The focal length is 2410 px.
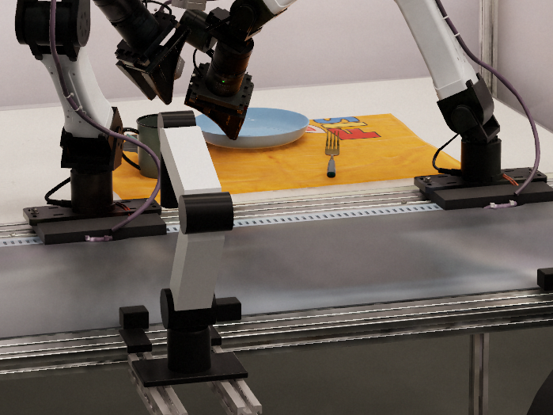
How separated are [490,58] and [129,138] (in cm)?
120.4

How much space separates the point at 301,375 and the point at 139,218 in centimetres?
167.9

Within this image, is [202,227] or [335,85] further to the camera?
[335,85]

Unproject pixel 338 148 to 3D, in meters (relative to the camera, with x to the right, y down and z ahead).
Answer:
(0.103, -0.097, 3.956)

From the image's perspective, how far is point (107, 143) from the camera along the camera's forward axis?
11.532 feet

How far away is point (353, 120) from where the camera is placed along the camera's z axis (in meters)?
4.163

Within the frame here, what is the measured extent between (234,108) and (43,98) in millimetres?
594

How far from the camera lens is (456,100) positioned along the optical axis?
3.676 metres

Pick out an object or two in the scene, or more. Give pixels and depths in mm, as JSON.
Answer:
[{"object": "fork", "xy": [335, 151], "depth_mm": 3950}]

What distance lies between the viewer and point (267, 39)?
4.415 m

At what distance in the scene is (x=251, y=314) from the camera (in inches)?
124.09

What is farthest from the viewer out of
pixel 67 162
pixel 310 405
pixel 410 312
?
pixel 310 405

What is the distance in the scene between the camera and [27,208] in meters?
3.574

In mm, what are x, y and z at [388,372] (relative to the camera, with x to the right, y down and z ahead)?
(241, 354, 5173)

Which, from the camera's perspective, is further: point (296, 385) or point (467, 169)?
point (296, 385)

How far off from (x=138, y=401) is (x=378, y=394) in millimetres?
503

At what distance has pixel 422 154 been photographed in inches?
155.17

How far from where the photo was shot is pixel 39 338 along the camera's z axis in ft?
10.065
